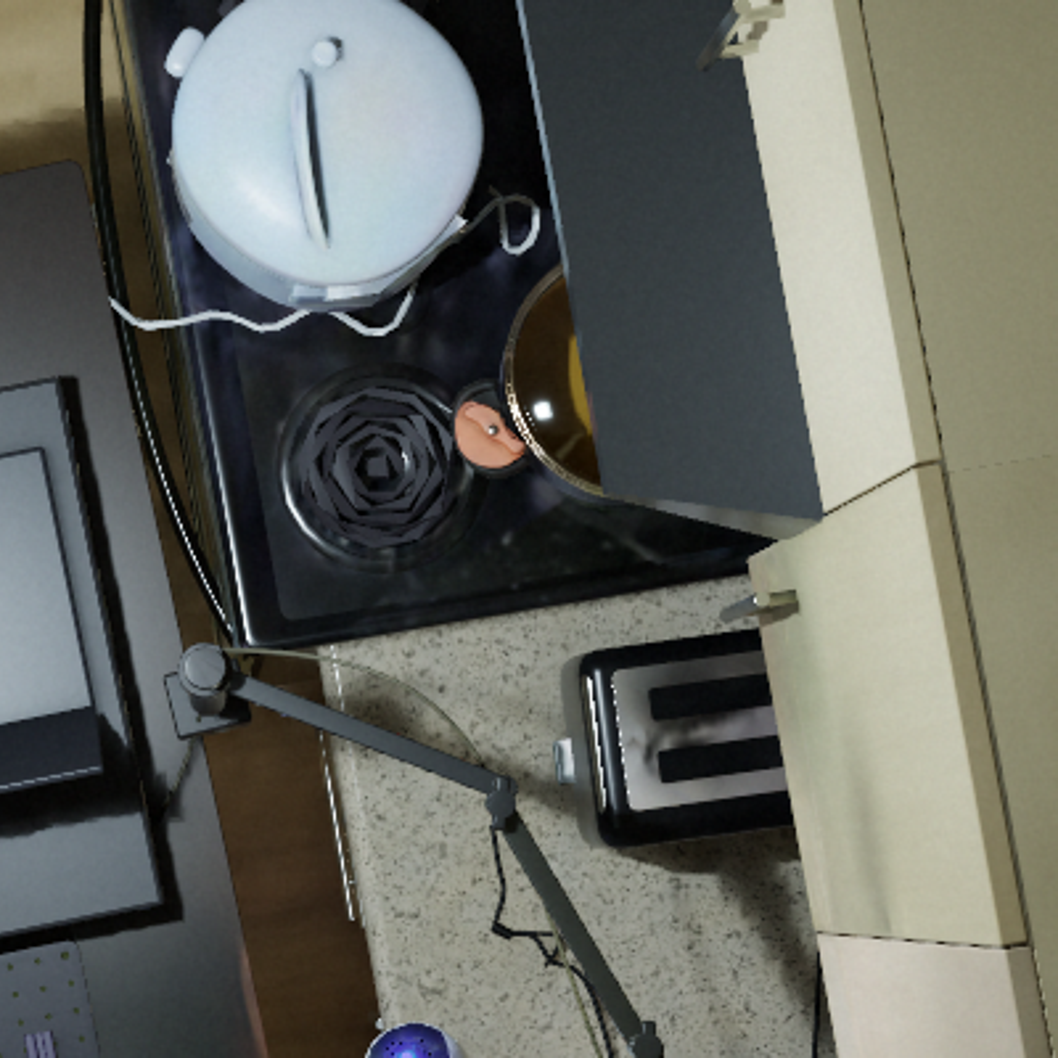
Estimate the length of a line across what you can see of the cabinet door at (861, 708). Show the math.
Physical size ≈ 29.3 cm
Opposite edges: (826, 516), (903, 938)
Size in pixels = sqrt((903 - 826)^2 + (938 - 516)^2) = 429 px
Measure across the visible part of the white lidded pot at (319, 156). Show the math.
Physical size ≈ 26.4 cm
Opposite edges: (169, 156), (480, 156)
Size in pixels = 480 - 169 = 311 px
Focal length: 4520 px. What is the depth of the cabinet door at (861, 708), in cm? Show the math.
Depth = focal length * physical size / size in pixels = 4520 * 29.3 / 429 = 308.7 cm
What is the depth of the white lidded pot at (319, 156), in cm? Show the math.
Depth = focal length * physical size / size in pixels = 4520 * 26.4 / 311 = 383.7 cm
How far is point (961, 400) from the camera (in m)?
2.75
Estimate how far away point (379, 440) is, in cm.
405.5
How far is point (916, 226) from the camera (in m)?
2.76
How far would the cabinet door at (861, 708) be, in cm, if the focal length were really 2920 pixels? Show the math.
Depth = focal length * physical size / size in pixels = 2920 * 29.3 / 429 = 199.4 cm
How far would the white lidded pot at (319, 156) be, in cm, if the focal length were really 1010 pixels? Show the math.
Depth = focal length * physical size / size in pixels = 1010 * 26.4 / 311 = 85.7 cm
